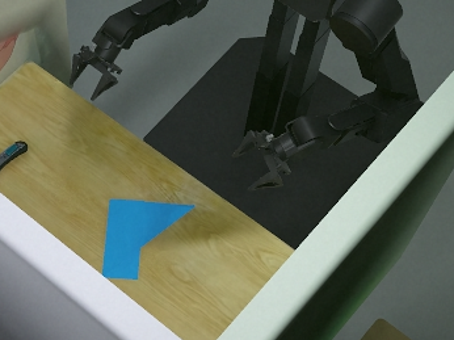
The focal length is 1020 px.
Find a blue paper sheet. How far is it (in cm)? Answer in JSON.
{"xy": [148, 226], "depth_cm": 245.4}
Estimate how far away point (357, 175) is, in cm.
306.3
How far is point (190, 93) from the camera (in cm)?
320.0
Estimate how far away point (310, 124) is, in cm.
231.2
